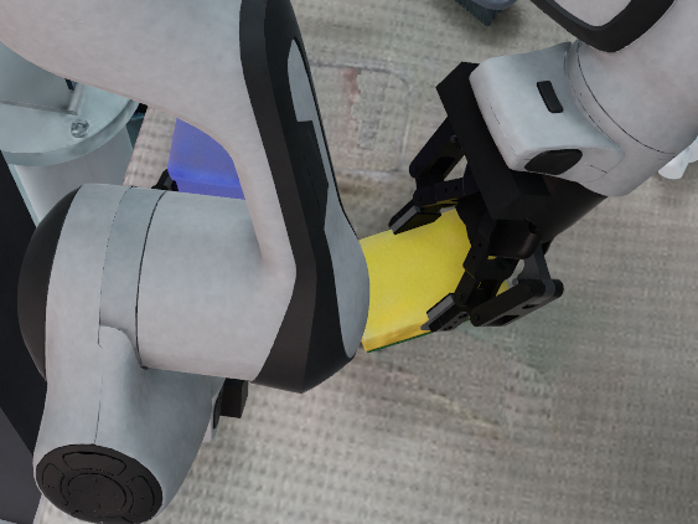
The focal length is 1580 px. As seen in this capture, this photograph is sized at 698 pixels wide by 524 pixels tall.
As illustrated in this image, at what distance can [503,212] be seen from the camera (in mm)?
878

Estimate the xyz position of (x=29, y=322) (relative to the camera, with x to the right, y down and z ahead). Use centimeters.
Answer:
(-17.0, 3.2, 83.9)

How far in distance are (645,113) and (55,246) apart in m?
0.33

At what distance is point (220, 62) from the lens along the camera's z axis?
0.68 m

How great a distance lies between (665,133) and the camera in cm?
87.1

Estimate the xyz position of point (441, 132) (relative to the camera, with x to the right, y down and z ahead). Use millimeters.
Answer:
(59, -82, 1005)

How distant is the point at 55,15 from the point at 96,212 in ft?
0.63

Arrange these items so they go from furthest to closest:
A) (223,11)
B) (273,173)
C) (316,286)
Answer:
(316,286), (273,173), (223,11)

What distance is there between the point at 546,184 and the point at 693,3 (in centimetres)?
14.6

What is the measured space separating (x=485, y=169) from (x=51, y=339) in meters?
0.26

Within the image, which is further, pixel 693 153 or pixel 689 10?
pixel 693 153

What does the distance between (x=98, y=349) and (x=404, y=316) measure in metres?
0.26

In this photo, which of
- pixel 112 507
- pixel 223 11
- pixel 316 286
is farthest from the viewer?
pixel 112 507

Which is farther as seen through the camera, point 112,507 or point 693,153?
point 693,153

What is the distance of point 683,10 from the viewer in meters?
0.82

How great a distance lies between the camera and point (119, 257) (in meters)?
0.81

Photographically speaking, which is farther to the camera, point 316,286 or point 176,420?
point 176,420

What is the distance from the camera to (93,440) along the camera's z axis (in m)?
0.81

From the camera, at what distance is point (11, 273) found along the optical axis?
1317 mm

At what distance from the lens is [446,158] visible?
3.376ft

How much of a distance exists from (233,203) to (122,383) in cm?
11.1

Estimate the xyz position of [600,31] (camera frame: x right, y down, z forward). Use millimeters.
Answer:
(133, -121, 836)

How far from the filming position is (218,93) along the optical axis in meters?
0.69
